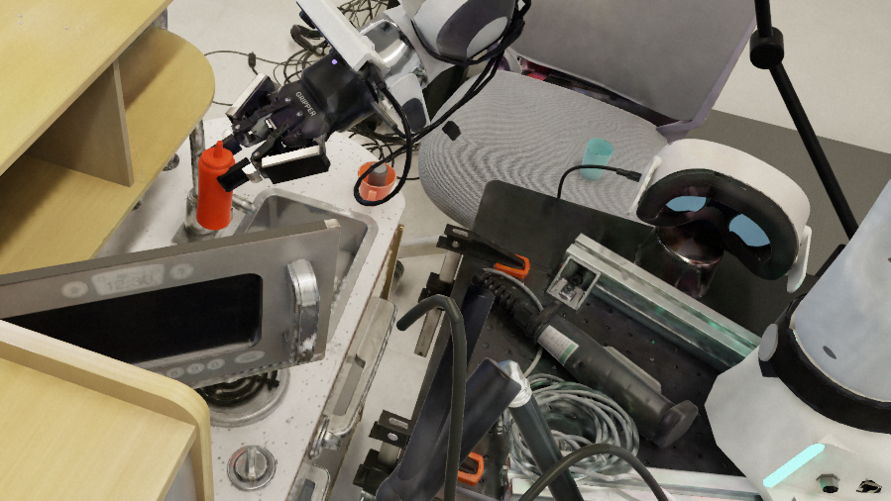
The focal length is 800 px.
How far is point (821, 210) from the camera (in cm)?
219.0
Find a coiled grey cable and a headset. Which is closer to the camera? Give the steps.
Coiled grey cable: pixel (543, 396), depth ~ 76.8 cm
Headset: pixel (752, 192), depth ~ 85.4 cm
Compare the depths: 76.8 < 85.4
Closer: coiled grey cable
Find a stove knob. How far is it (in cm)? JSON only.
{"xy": [245, 470], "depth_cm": 86.2}
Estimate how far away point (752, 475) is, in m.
0.72
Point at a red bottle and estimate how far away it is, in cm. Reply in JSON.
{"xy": [212, 158], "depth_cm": 77.0}
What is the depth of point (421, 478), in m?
0.41
